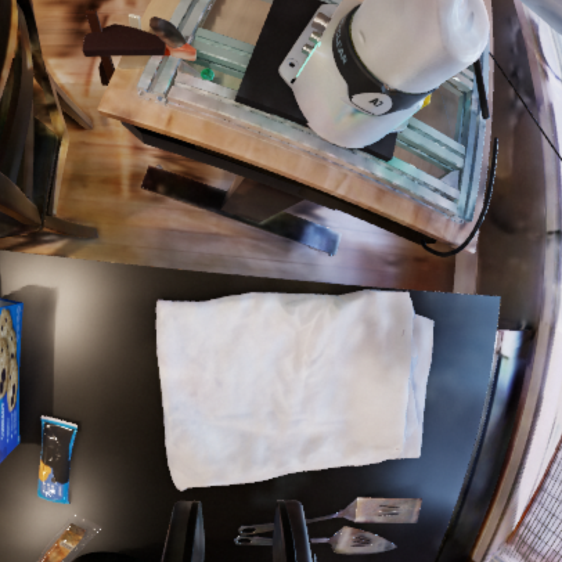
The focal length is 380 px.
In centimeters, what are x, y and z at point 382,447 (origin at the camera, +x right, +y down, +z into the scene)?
(14.4, 23.1, 48.5)

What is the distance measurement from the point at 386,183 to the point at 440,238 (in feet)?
0.458

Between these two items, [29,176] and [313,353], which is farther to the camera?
[29,176]

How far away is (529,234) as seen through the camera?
1086 mm

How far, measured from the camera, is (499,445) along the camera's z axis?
100.7 cm

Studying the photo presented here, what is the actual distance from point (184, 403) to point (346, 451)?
23.0cm

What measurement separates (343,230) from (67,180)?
952 millimetres

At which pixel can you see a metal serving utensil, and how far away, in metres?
(409, 510), 0.507 metres

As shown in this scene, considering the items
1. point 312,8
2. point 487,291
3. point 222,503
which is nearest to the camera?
point 312,8

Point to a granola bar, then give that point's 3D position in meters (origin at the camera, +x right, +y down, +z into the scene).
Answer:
(60,463), at (-0.278, 0.243, 0.397)

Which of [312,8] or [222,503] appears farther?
[222,503]

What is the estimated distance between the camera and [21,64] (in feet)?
1.296

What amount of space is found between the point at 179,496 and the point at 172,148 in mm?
487

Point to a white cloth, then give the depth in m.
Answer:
(288, 386), 0.476 m

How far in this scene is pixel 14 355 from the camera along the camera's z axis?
0.372 metres

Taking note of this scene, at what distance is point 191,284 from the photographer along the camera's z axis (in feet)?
1.469

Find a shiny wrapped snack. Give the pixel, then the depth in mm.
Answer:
(83, 532), 405 mm

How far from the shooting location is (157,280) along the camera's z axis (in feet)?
1.433

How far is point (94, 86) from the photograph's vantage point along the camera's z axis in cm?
106.1

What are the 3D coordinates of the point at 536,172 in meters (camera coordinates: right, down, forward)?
(0.865, -0.341, 1.046)

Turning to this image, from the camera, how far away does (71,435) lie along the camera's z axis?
16.01 inches
